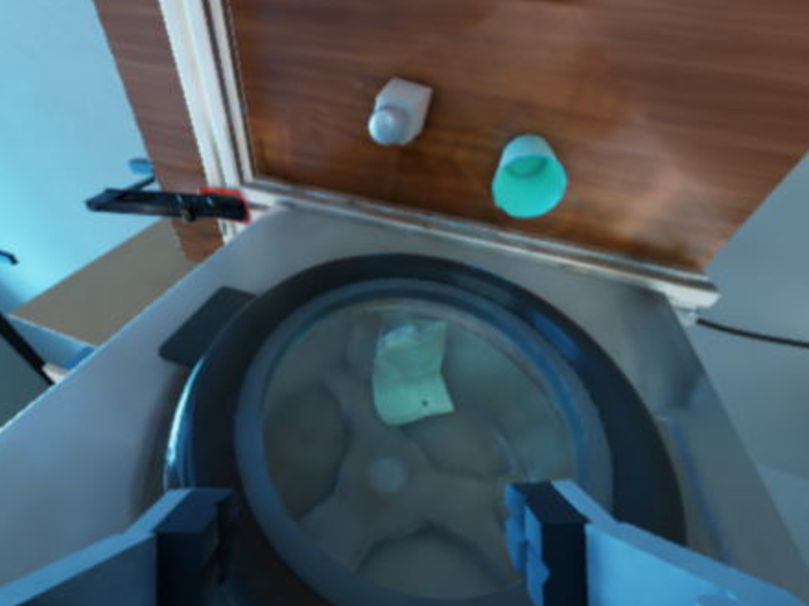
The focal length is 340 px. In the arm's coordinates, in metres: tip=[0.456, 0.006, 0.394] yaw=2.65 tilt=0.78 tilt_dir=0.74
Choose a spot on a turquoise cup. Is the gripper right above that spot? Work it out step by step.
Turquoise cup: pixel (524, 159)
Where the gripper would land: (474, 139)
Error right in the image ~ 0.045 m
Error up in the image ~ -0.012 m
Image right, in the arm's axes = (cos(yaw), sin(yaw)) = (cos(2.65), sin(2.65)) = (-0.882, 0.472)
Image up, in the arm's axes = (-sin(yaw), cos(yaw)) = (-0.472, -0.882)
Move = error right * image right + error up * image up = 0.045 * (-0.882, 0.472) + (-0.012) * (-0.472, -0.882) = (-0.034, 0.032) m
Goal = tip + move = (0.456, 0.006) + (-0.034, 0.032) = (0.422, 0.038) m
Distance to move = sqrt((-0.034)**2 + 0.032**2) = 0.047 m
Lined up (within 0.02 m)? 0.047 >= 0.02, so no
